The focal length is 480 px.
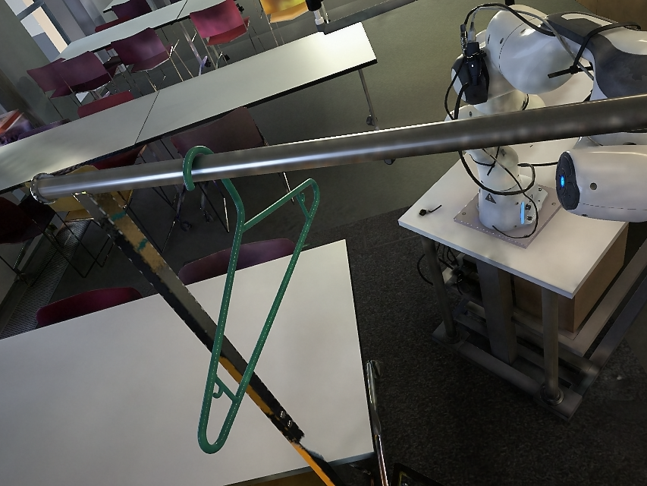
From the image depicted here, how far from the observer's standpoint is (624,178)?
1.649ft

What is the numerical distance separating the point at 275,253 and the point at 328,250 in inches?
9.27

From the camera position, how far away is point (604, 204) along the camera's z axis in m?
0.519

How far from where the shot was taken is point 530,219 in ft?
4.546

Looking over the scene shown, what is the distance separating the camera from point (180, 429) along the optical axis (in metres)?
1.325

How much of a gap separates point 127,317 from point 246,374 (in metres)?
1.349

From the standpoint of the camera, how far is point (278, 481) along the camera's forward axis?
145.3 centimetres

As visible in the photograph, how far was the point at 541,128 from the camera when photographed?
1.154 feet

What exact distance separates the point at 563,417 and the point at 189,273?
1.448m

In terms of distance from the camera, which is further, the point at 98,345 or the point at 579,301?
the point at 98,345

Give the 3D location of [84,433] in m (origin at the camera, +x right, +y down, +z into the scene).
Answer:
(-0.693, 0.555, 1.428)

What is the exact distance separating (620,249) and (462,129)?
149.3 cm

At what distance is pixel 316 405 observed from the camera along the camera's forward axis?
1236mm

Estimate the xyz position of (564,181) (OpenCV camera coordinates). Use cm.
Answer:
(28.3, -7.3, 55.0)

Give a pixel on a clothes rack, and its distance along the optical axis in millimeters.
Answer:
[475,131], 370 millimeters

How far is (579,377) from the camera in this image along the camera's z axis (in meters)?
1.711

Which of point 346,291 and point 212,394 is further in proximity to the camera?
point 346,291

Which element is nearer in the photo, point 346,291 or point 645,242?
point 346,291

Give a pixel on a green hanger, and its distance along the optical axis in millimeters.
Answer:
[237, 200], 550 millimeters
